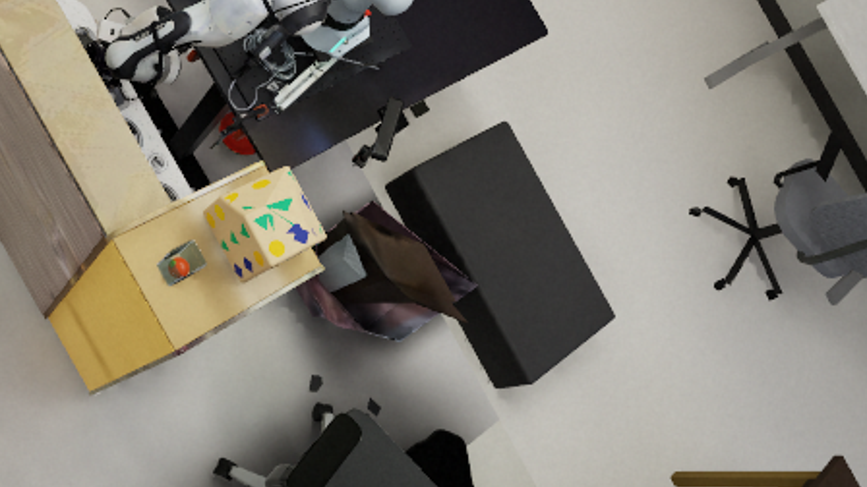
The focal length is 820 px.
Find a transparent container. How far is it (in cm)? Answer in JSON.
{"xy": [175, 277], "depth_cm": 160.7}
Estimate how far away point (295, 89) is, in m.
2.248
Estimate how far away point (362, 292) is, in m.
2.698
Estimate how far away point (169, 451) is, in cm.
255.2
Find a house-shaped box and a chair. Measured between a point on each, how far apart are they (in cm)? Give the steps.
House-shaped box: pixel (262, 240), depth: about 159.4 cm
Chair: pixel (355, 476), depth: about 235.2 cm
Gap across the image: about 73.2 cm
Depth gap = 235.2 - 159.4 = 75.8 cm
Distance = sqrt(gap across the image^2 + depth gap^2) = sqrt(73.2^2 + 75.8^2) = 105.4 cm
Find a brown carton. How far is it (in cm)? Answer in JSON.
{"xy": [389, 279], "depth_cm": 245.8}
